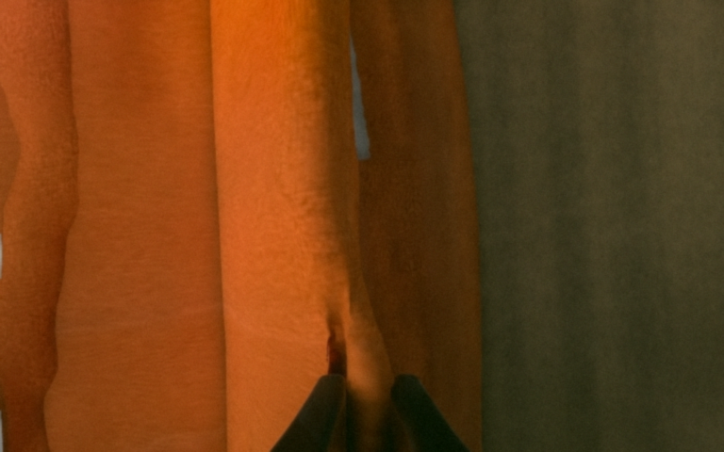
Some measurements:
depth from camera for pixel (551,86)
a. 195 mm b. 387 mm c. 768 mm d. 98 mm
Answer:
a. 195 mm
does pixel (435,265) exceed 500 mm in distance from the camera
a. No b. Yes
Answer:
a. No
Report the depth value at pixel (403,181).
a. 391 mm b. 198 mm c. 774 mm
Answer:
b. 198 mm
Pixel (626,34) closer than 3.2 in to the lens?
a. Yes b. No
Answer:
b. No
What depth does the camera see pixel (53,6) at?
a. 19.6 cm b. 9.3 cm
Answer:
a. 19.6 cm
